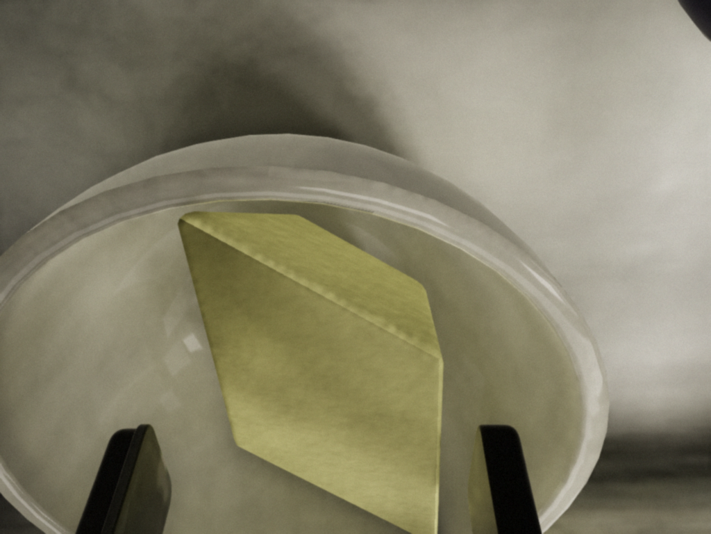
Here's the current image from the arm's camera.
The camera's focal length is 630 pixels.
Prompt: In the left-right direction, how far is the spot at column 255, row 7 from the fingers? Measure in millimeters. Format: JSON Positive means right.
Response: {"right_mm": -12}

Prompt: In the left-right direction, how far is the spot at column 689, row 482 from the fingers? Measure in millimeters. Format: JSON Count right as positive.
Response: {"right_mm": 116}

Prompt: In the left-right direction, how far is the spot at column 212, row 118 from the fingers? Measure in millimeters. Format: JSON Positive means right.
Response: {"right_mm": -23}

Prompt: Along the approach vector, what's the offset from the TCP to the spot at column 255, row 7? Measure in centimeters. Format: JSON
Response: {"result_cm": 5.5}

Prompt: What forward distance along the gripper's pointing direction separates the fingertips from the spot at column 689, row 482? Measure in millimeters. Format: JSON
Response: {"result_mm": 48}

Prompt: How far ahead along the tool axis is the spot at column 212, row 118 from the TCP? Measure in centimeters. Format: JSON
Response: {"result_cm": 5.5}

